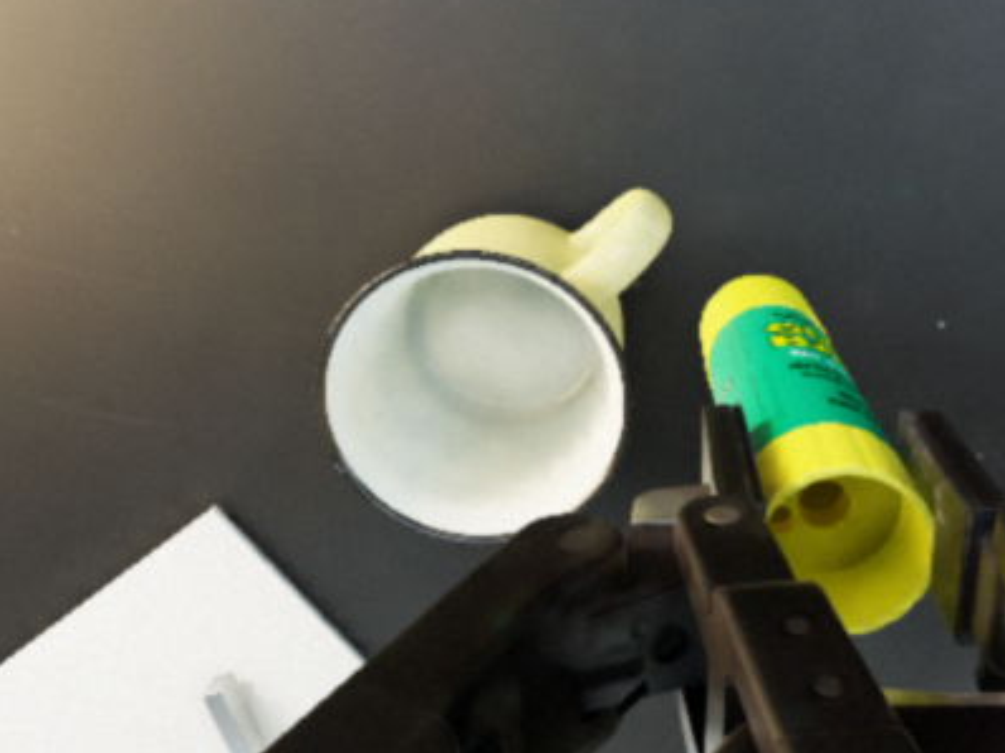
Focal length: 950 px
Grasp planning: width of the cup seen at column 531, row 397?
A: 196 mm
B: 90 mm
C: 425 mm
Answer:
B
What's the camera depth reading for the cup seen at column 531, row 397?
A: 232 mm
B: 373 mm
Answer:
B
